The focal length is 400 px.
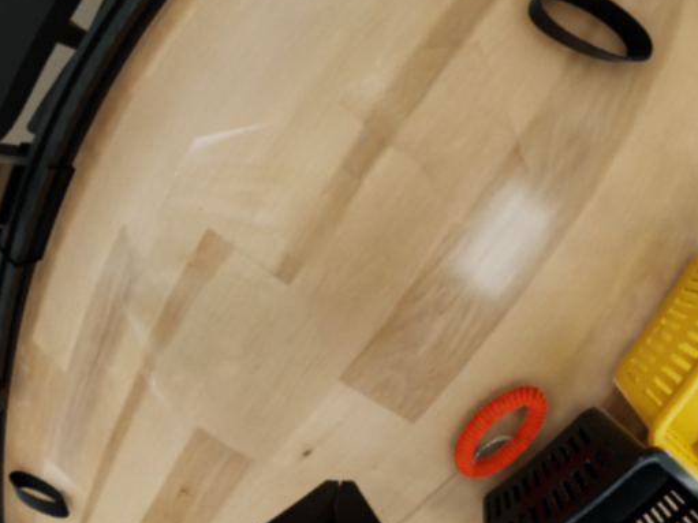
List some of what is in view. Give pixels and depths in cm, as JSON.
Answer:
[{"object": "orange red ring", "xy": [514, 399], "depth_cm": 17.6}, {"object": "black basket", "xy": [631, 499], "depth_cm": 19.6}, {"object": "wide black rubber band", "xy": [30, 500], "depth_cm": 21.0}, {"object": "yellow basket", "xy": [675, 391], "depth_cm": 12.7}]

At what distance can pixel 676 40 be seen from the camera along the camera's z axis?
141 millimetres

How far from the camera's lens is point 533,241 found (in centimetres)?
16.9

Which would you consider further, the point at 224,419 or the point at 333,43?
the point at 224,419

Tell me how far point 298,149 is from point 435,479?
18.8 centimetres

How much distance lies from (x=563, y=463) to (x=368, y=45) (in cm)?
22.1

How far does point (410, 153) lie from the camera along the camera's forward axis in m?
0.17

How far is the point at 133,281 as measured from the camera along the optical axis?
0.18 meters

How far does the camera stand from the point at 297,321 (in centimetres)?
18.3

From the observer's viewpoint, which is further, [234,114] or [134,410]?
[134,410]

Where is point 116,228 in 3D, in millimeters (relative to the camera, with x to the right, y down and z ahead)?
(-118, -15, 180)

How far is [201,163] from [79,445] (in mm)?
214

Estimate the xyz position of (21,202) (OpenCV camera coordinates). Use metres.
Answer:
(-0.177, -0.028, 0.163)

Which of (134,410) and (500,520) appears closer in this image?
(500,520)

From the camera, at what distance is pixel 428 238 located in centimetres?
17.2

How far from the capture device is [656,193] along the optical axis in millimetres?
160

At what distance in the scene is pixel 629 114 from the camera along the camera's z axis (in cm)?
15.3

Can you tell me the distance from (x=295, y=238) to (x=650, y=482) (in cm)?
28.4
